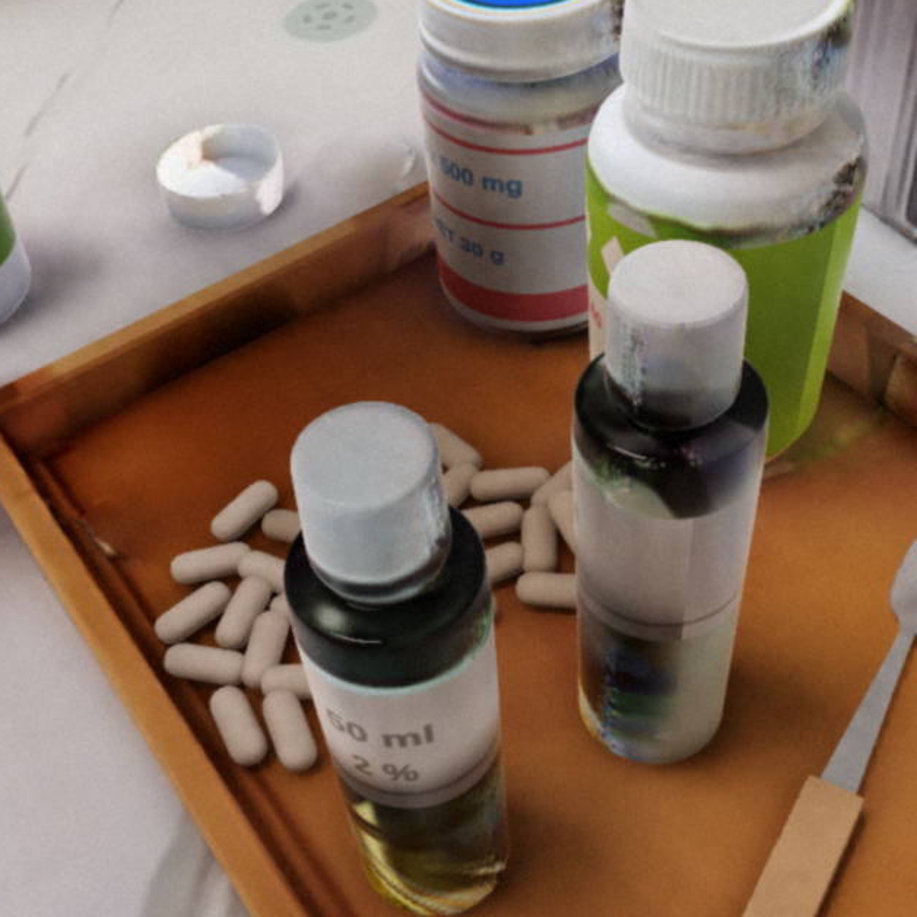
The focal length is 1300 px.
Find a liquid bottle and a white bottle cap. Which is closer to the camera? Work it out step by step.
Liquid bottle: at (437, 824), depth ≈ 20.9 cm
White bottle cap: at (200, 165), depth ≈ 41.8 cm
Compare the depths: 20.9 < 41.8
Answer: liquid bottle
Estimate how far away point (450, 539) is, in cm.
17.5
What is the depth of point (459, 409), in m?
0.323
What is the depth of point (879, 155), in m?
0.349
